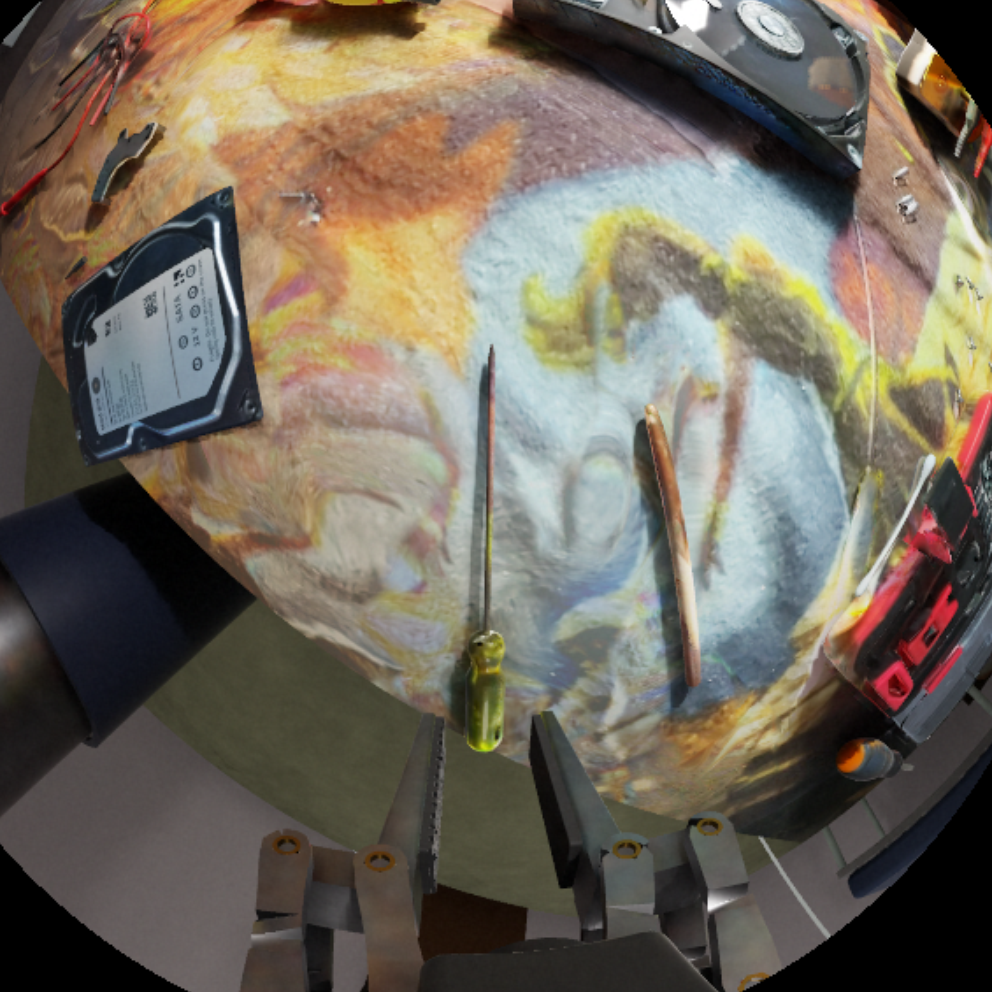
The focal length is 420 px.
<question>Looking at the image, how far left or right of the fingertips is the hard drive near (x=186, y=334)?</question>
<answer>Roughly 124 millimetres to the left.</answer>
<question>Looking at the image, how far left or right of the fingertips is the thin brown rod near (x=682, y=576)?</question>
<answer>Roughly 69 millimetres to the right.</answer>
<question>Looking at the image, how far left or right of the fingertips is the point at (x=111, y=587)?</question>
<answer>Roughly 235 millimetres to the left.</answer>
<question>Looking at the image, how far left or right of the fingertips is the point at (x=694, y=632)?</question>
<answer>Roughly 80 millimetres to the right.</answer>
<question>Looking at the image, how far left or right of the fingertips is the point at (x=148, y=436)?</question>
<answer>Roughly 158 millimetres to the left.</answer>
